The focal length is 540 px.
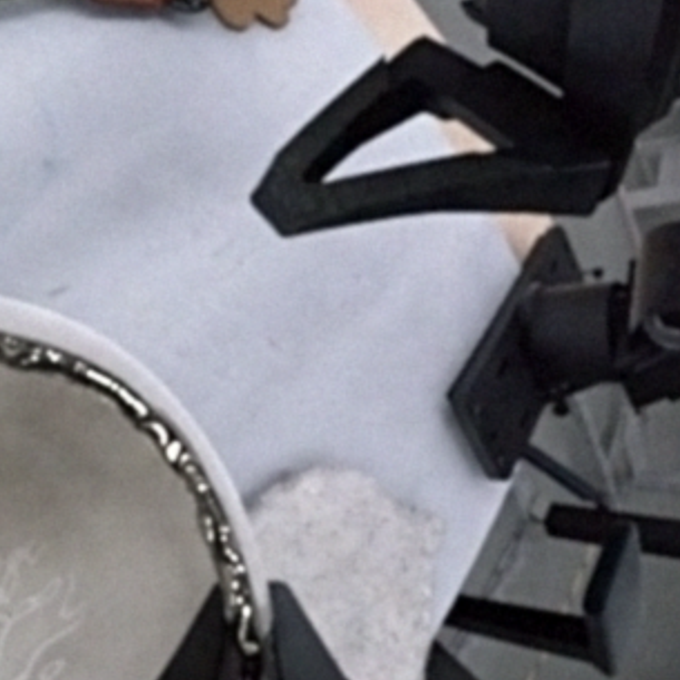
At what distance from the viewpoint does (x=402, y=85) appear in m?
0.131

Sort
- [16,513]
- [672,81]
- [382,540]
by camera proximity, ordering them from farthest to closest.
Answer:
[382,540] > [16,513] > [672,81]

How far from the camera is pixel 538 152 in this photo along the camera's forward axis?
11.5 cm

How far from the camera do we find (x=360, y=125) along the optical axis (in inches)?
4.92

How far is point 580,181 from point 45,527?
161 mm

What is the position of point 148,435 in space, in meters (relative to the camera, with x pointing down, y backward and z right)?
(0.013, -0.069, -0.026)

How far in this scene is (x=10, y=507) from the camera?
121mm

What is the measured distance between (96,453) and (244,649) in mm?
75

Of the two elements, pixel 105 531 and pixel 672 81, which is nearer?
pixel 672 81

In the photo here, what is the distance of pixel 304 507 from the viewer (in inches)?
7.75

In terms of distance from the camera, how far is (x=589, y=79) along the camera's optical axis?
0.346ft

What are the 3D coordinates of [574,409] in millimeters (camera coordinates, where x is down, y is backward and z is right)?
(196, -1659, 773)

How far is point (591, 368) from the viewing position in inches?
11.65

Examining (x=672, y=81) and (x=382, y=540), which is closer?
(x=672, y=81)

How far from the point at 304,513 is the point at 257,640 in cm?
13.3

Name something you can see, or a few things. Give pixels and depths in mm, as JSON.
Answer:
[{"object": "keychain", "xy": [232, 1], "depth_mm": 222}]

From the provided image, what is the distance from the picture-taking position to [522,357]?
0.324m
